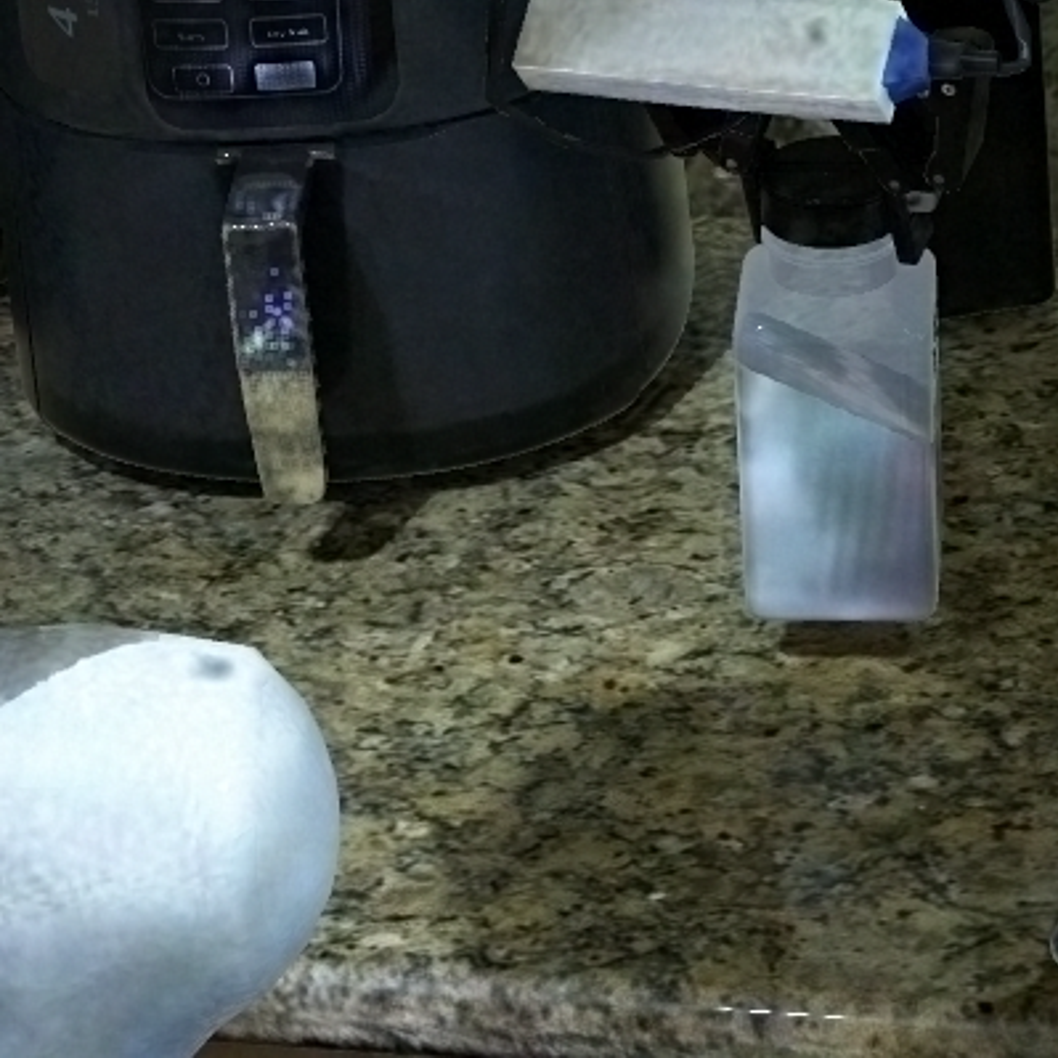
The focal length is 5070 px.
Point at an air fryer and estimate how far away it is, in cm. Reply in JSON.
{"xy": [388, 335], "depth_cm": 204.2}
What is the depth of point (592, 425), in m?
2.102
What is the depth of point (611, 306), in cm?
208.5
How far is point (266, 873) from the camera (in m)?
1.312
